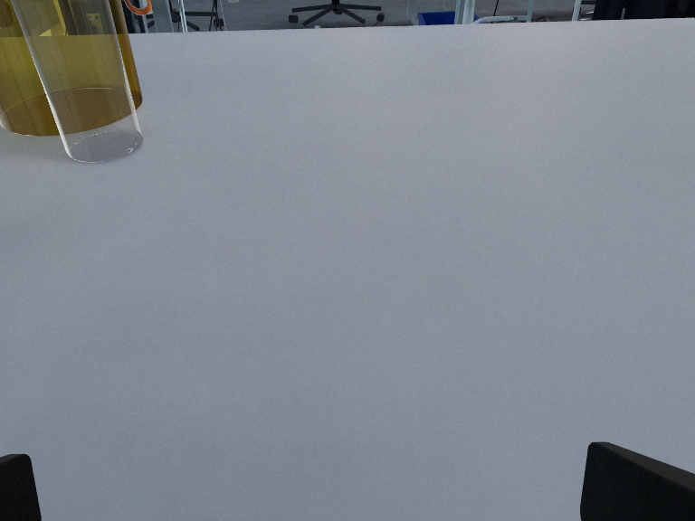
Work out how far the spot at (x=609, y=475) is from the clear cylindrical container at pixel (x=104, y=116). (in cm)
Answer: My estimate is 46.7cm.
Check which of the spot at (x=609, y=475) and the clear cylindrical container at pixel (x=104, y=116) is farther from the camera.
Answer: The farther one is the clear cylindrical container at pixel (x=104, y=116).
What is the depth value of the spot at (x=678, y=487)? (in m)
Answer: Around 0.064m.
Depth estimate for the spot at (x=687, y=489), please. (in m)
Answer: Close to 0.063m.
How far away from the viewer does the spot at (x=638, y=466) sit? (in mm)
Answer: 73mm or so.
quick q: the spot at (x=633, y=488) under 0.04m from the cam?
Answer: Nope
